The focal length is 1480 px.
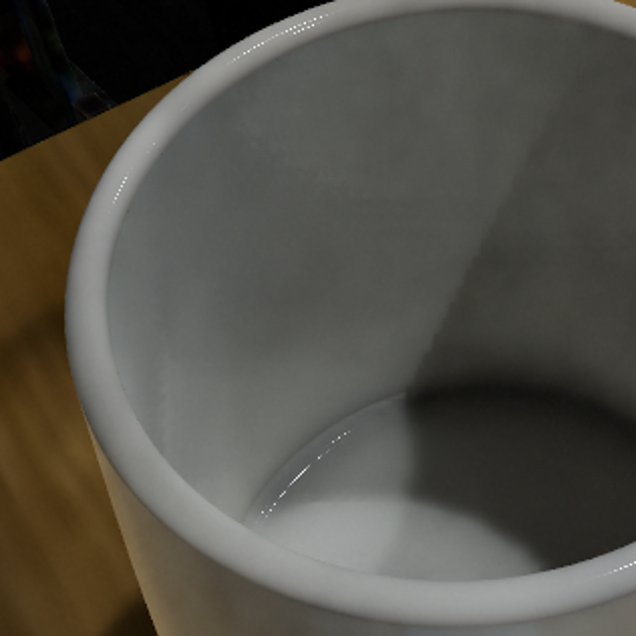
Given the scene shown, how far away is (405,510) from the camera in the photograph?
10.06 inches

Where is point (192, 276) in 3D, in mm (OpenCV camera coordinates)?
(-17, -5, 201)

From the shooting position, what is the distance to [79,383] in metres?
0.16

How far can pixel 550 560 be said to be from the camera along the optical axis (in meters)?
0.25

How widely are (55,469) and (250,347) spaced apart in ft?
0.22

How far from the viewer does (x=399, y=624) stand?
0.14 metres

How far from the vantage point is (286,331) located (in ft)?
0.77

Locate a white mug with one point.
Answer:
(552, 475)

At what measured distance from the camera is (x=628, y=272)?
0.22m

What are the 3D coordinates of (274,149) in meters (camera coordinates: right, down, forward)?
(-0.006, -0.022, 0.199)

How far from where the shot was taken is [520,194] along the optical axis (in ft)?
0.72

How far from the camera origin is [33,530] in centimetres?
27.0
